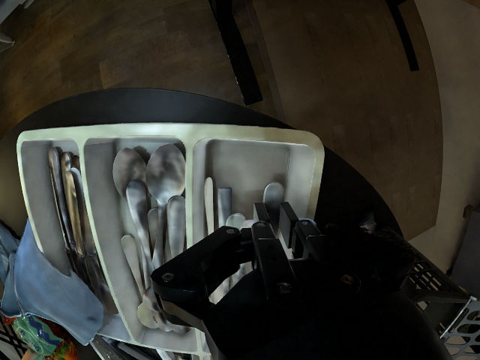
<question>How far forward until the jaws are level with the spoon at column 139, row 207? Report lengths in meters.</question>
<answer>0.018 meters.</answer>
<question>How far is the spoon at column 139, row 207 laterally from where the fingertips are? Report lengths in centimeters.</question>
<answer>11.9 centimeters left.</answer>
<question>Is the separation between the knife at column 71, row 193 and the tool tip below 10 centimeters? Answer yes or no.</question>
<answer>No.</answer>
